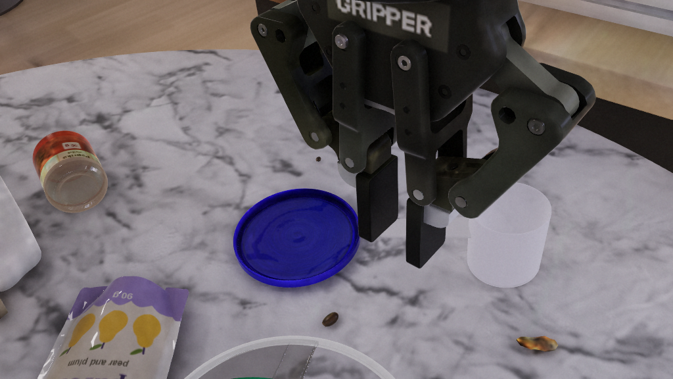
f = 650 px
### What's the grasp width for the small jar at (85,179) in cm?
Around 4.3 centimetres, I'd say.

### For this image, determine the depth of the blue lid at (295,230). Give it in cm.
Estimated at 45.2 centimetres.

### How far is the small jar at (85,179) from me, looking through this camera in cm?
Somewhere near 47.6 centimetres.

